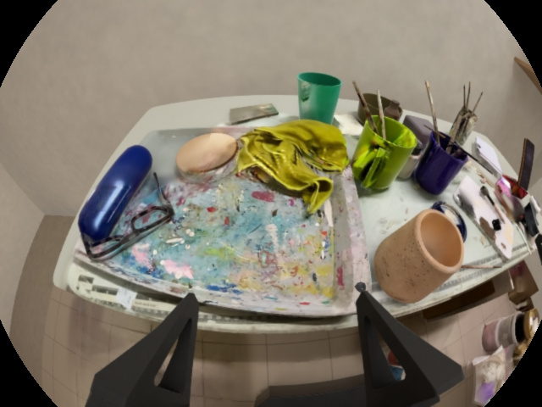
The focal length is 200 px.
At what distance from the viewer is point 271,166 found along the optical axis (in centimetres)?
28.4

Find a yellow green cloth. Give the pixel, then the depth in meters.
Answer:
[295, 170], 0.278 meters

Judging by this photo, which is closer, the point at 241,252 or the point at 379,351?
the point at 379,351

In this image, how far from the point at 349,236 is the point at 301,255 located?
5.8 centimetres

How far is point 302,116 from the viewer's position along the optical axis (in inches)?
14.85

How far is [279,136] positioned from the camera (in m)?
0.312

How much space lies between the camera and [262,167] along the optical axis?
285 millimetres

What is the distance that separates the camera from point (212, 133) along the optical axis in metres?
0.348

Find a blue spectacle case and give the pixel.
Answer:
(122, 176)

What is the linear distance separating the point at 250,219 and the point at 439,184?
1.073 feet

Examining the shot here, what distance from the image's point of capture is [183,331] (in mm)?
93

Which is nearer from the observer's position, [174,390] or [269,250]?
[174,390]

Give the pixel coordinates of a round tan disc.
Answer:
(196, 155)

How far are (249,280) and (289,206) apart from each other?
11.1cm

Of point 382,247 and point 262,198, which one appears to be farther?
point 262,198

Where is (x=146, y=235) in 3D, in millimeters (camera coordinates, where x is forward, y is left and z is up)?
(242, 173, -44)

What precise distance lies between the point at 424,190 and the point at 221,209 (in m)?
0.353

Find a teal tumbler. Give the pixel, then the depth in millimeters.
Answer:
(323, 106), 337 millimeters

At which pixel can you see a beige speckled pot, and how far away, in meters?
[428, 248], 0.213 meters

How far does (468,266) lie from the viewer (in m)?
0.202

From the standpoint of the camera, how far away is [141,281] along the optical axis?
0.588ft

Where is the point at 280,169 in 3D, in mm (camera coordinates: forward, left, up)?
(282, -14, 48)
